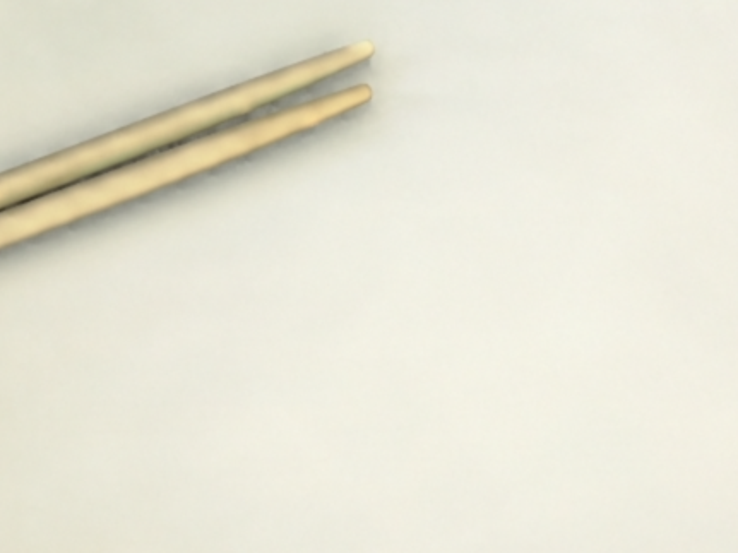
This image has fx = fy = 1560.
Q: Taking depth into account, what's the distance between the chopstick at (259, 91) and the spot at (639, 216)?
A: 0.075 m
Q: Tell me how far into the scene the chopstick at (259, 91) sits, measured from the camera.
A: 0.289 m
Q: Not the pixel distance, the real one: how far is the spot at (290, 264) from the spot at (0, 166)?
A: 0.056 m
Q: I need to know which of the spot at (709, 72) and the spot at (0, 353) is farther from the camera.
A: The spot at (709, 72)
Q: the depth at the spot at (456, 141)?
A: 0.296 m
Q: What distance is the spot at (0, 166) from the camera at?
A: 0.282 m
